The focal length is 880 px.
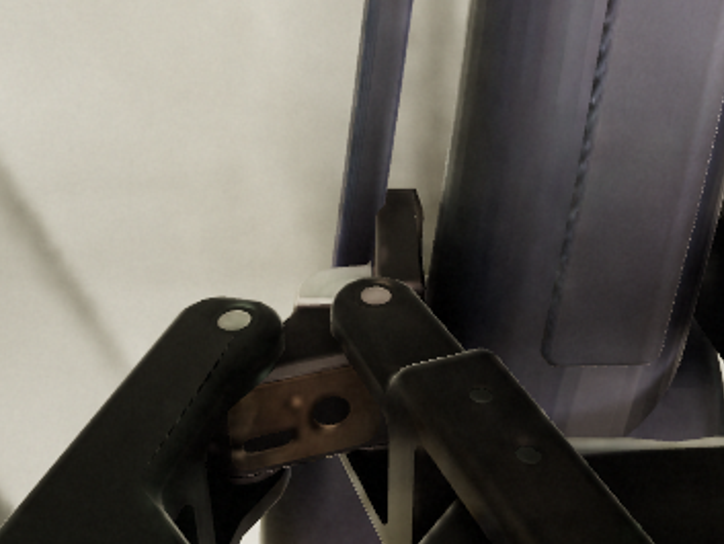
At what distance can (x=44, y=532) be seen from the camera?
0.270 ft

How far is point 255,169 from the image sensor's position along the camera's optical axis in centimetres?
21.3

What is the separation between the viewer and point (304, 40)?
7.80 inches

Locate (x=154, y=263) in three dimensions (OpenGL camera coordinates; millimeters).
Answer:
(-52, 2, -225)

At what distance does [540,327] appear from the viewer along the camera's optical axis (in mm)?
139

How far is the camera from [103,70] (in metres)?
0.20

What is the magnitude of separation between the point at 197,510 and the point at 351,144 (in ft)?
0.22

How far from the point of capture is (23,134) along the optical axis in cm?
20.8

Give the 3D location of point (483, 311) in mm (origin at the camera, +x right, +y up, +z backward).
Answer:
(20, -6, -142)

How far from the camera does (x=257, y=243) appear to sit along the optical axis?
22.2 cm

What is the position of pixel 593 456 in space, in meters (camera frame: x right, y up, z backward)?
(0.025, -0.020, -0.094)

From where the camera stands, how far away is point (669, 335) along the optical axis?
0.14m

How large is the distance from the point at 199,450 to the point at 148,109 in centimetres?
12.5

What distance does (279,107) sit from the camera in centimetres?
20.6

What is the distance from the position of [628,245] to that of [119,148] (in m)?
0.13
